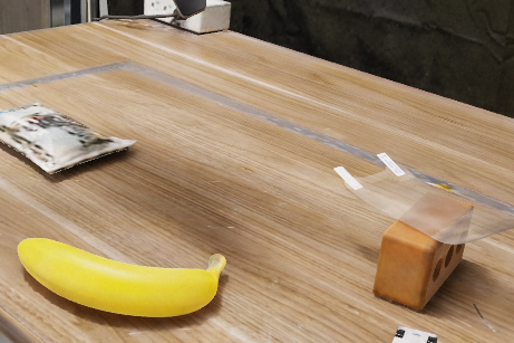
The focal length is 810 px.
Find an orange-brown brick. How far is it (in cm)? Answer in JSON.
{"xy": [418, 269], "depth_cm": 60.1}
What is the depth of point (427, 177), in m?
0.851
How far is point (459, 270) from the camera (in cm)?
67.7
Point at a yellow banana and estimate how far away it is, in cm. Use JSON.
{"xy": [113, 289], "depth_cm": 56.2}
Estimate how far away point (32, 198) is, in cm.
74.4
